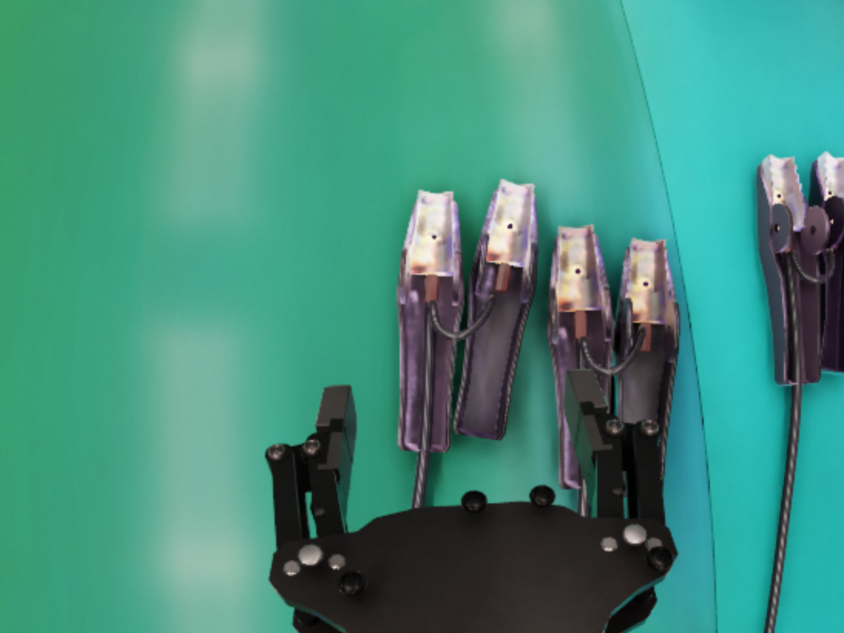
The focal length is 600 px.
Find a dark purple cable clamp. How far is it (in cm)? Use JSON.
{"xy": [420, 331], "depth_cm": 26.9}
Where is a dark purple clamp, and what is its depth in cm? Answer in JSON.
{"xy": [807, 311], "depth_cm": 26.3}
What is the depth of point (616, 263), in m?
0.282
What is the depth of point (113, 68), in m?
0.315
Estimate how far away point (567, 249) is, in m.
0.273
